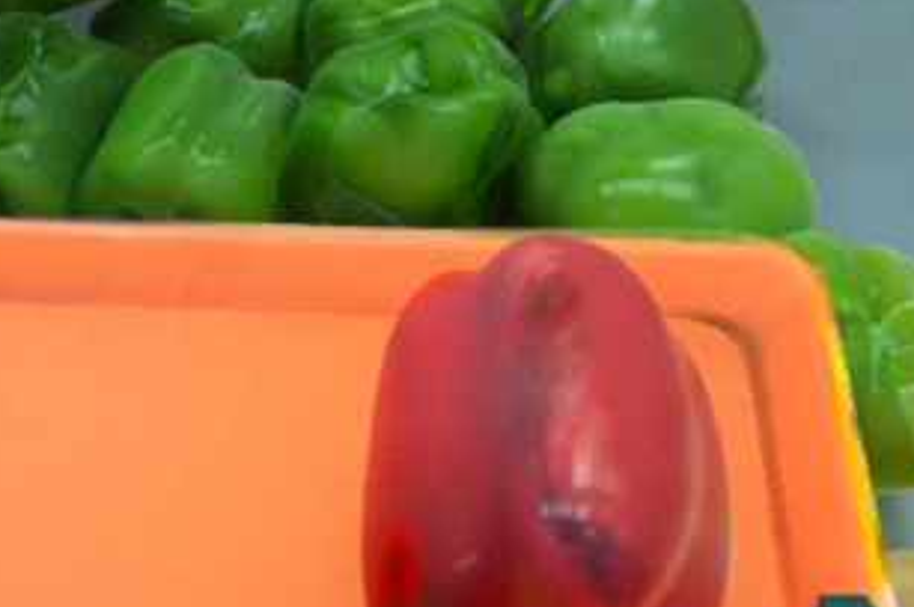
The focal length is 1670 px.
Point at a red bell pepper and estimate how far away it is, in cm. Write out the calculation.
Pixel: (611, 471)
Edges: (363, 504), (731, 504)
Apparent size = 731 − 363 = 368 px
Real size ≈ 6.2 cm
Distance = focal length × real size / apparent size = 1670 × 6.2 / 368 = 28.1 cm
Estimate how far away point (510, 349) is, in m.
0.28
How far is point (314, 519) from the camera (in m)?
0.34
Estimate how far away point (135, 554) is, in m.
0.33
